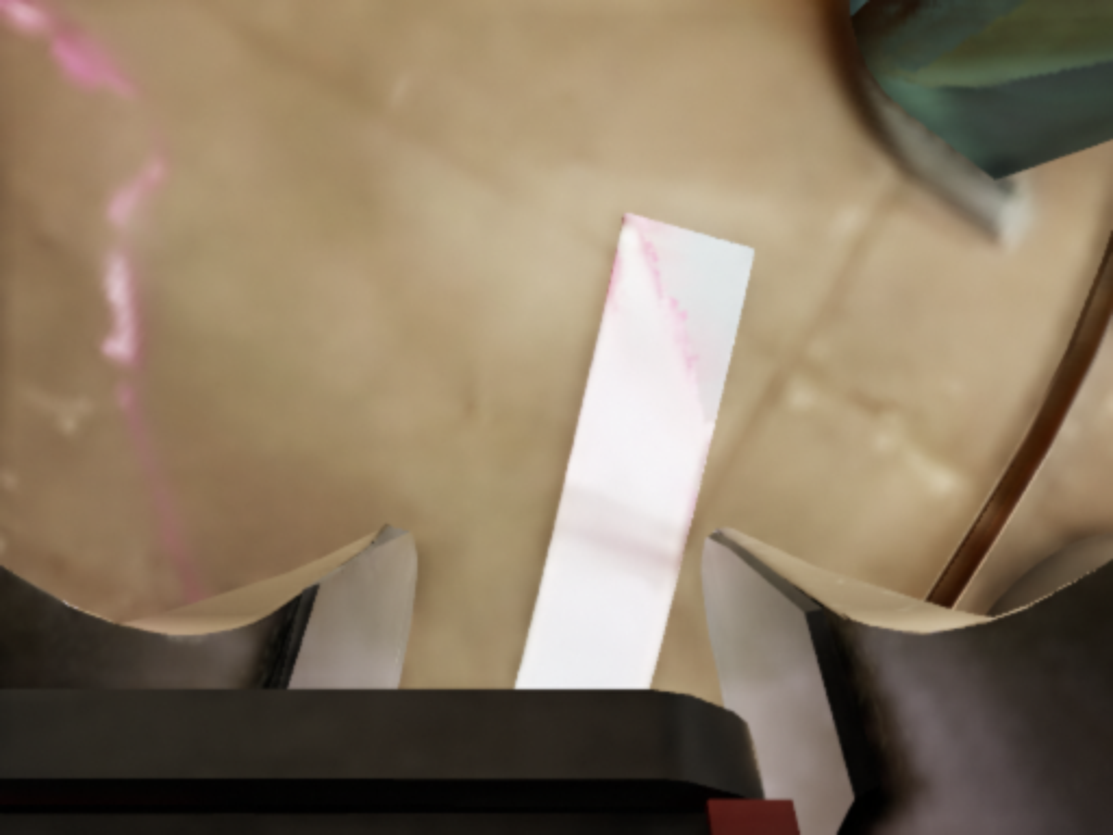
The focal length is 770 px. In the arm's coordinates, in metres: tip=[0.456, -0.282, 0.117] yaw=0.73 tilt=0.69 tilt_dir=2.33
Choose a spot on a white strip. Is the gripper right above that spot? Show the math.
White strip: pixel (588, 570)
Where the gripper would land: (558, 486)
Error right in the picture ≈ 0.007 m
Error up in the picture ≈ -0.020 m
Picture right, in the arm's axes = (cos(yaw), sin(yaw)) = (cos(0.73), sin(0.73)) = (0.745, 0.667)
Picture up, in the arm's axes = (-sin(yaw), cos(yaw)) = (-0.667, 0.745)
Move = error right × picture right + error up × picture up = 0.007 × (0.745, 0.667) + (-0.020) × (-0.667, 0.745) = (0.019, -0.010) m
Target = tip + move = (0.456, -0.282) + (0.019, -0.010) = (0.475, -0.292) m
Length of the move = √(0.019² + (-0.010)²) = 0.021 m
Lined up (within 0.02 m)? 0.021 ≥ 0.02, so no
